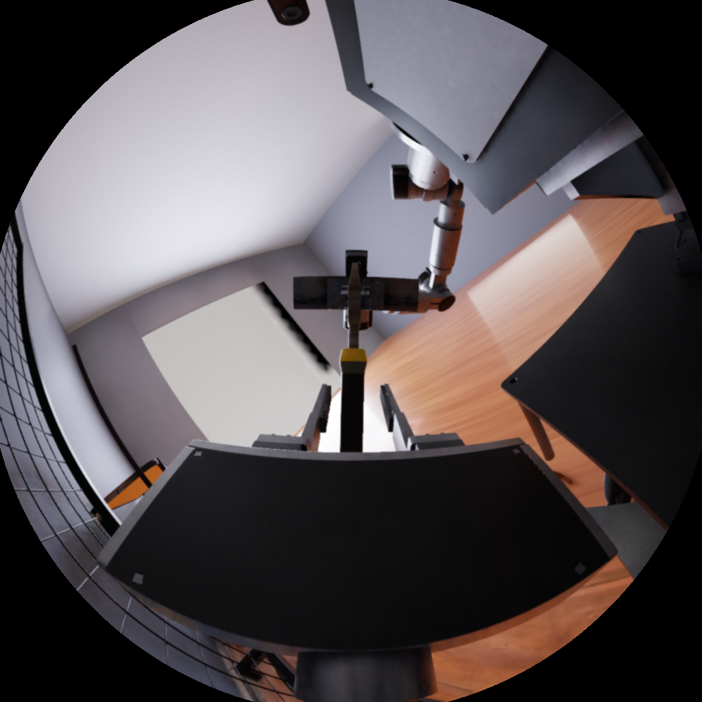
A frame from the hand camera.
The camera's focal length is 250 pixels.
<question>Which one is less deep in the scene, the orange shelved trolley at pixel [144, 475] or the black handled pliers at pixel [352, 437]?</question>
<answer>The black handled pliers</answer>
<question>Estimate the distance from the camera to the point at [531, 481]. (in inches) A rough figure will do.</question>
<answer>Roughly 3 in</answer>
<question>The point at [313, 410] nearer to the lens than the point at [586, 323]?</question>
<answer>Yep</answer>
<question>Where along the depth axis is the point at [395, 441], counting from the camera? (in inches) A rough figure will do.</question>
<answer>Roughly 6 in</answer>
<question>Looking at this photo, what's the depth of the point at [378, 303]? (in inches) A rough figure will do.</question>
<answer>Roughly 12 in</answer>
